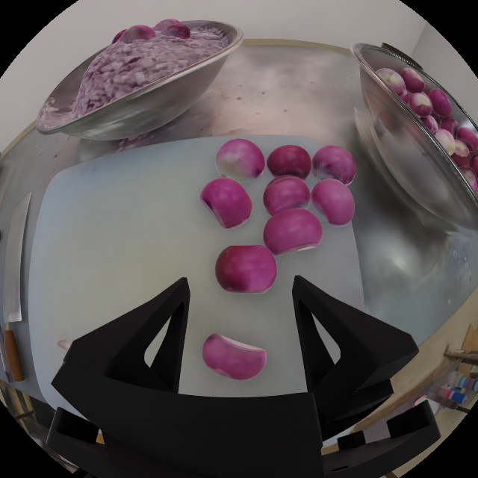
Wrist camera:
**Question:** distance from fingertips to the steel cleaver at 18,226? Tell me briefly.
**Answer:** Something like 42.7 centimetres.

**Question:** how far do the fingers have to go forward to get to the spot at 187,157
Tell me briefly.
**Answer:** Close to 12.5 centimetres.

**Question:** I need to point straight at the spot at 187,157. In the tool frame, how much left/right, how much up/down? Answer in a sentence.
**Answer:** It's 5.5 centimetres to the left and 6.1 centimetres up.

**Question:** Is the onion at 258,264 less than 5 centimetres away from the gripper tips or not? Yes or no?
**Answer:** yes

